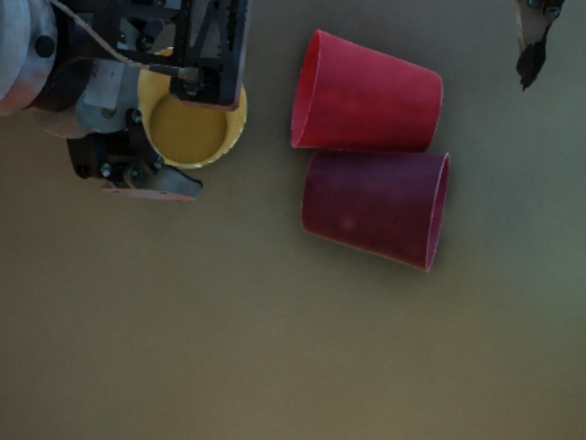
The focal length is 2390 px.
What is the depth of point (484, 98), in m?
1.585
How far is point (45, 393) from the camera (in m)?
1.563
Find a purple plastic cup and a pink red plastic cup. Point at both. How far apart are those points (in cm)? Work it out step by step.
Purple plastic cup: pixel (372, 201), depth: about 151.1 cm
Pink red plastic cup: pixel (379, 117), depth: about 152.1 cm
Difference across the image: about 5.4 cm
Depth difference = 152.1 - 151.1 = 1.0 cm
Straight-line distance = sqrt(difference across the image^2 + depth difference^2) = sqrt(5.4^2 + 1.0^2) = 5.5 cm
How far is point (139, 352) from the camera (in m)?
1.566
